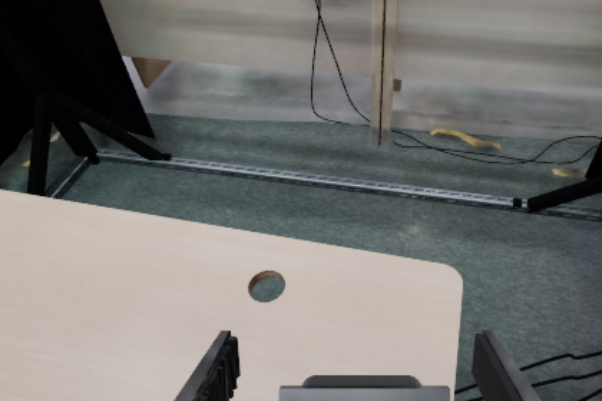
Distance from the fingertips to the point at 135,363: 420 mm.
